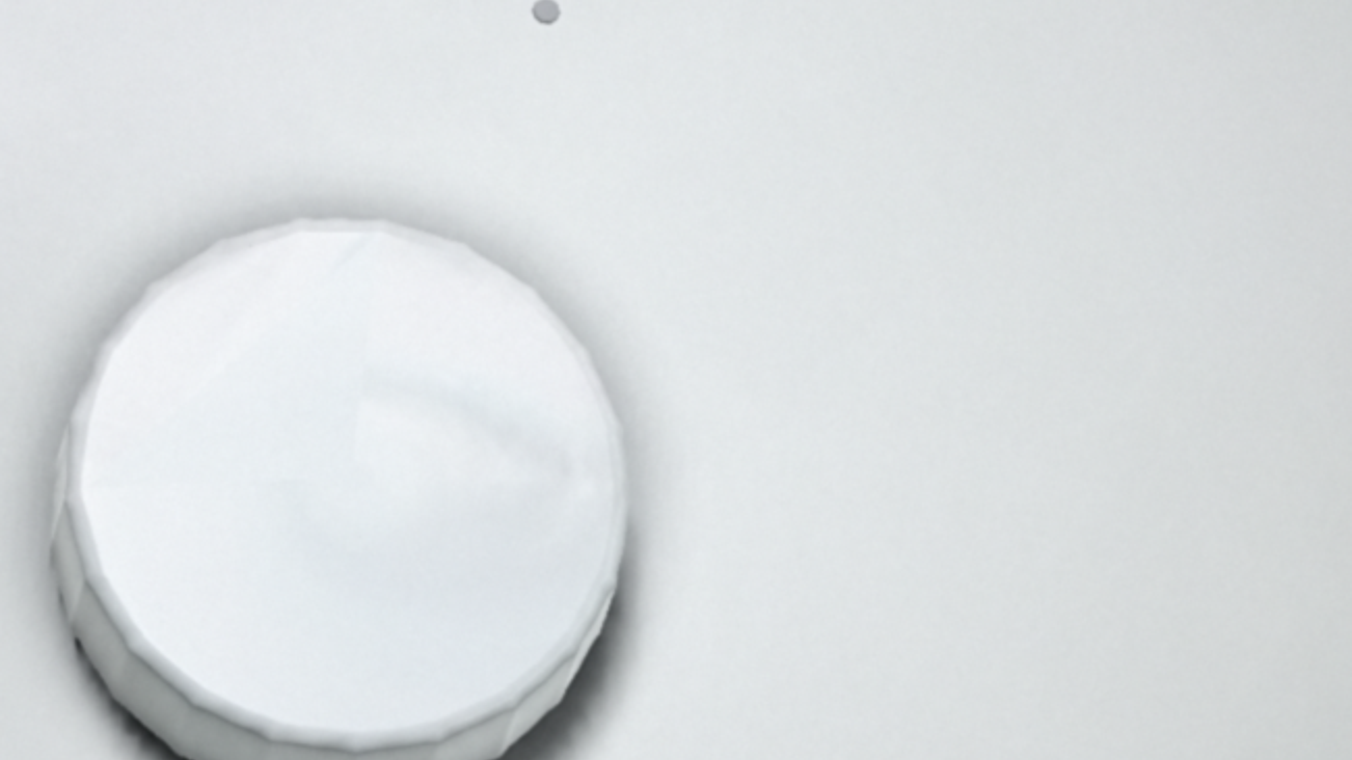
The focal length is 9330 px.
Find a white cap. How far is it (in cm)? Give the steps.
Location: (408, 470)
Opposite edges: (66, 429), (614, 593)
Apparent size = sqrt((614 - 66)^2 + (593 - 429)^2) = 572 px
Physical size ≈ 4.0 cm
Distance from the camera = focal length * physical size / apparent size = 9330 * 4.0 / 572 = 65.2 cm
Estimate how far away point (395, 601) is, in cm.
64.3
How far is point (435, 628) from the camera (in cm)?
64.3
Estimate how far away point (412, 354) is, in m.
0.649
